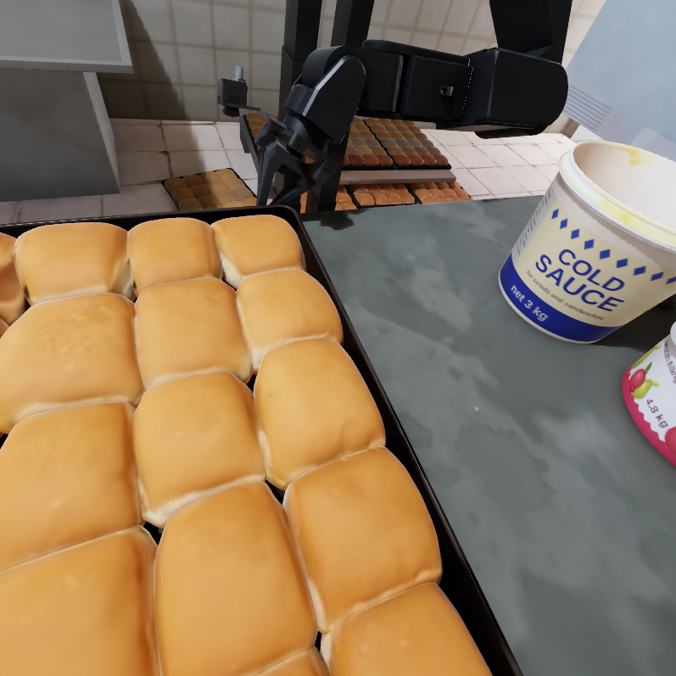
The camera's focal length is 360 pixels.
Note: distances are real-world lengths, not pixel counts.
[INFO] distance between pixel (663, 187) and pixel (196, 305): 51.9 cm.
[INFO] pixel (214, 386) depth: 26.5 cm.
[INFO] dist pixel (78, 466) to pixel (6, 464): 3.9 cm.
